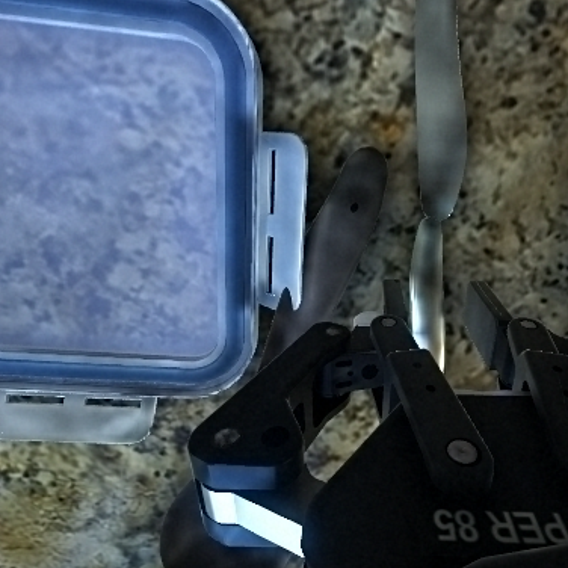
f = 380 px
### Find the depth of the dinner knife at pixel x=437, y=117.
151 mm

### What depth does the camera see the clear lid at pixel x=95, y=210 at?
186 mm

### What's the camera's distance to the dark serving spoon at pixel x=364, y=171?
155 mm

